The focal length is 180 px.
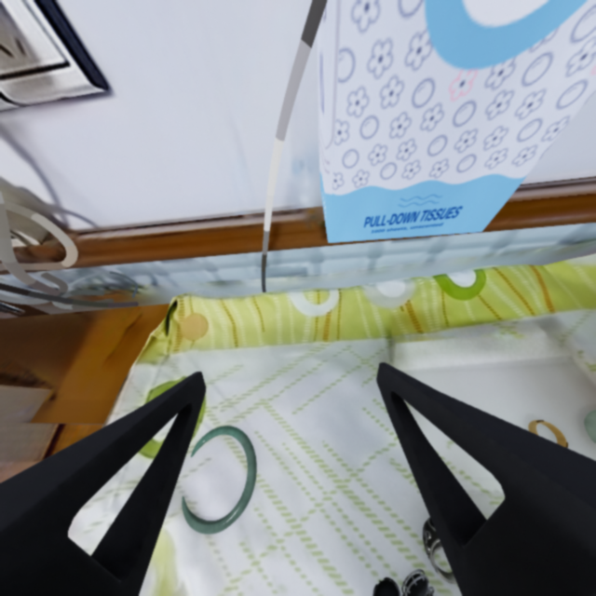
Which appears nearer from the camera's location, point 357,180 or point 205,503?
point 357,180

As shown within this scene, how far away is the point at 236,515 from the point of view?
150mm

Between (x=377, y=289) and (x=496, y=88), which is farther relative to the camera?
(x=377, y=289)

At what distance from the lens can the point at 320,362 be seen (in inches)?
8.47

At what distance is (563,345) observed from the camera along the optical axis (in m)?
0.200

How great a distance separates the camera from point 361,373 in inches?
8.12

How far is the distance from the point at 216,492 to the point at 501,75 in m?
0.344

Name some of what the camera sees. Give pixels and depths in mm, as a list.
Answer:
- black stone jewelry [413, 589]: 123 mm
- green jade bangle [209, 529]: 147 mm
- hanging cable [294, 86]: 90 mm

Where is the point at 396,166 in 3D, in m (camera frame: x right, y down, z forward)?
(0.069, -0.092, 0.128)

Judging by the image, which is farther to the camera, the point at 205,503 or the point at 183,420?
the point at 205,503

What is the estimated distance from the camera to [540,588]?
40 millimetres

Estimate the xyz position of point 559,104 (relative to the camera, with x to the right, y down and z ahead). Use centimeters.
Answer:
(14.9, -11.0, 10.4)

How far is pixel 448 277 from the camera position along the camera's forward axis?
0.245 metres

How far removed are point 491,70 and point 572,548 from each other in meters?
0.180

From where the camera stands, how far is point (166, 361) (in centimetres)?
22.0

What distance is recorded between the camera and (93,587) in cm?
4.6

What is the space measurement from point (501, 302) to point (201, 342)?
38.6cm

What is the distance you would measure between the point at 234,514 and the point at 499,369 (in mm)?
296
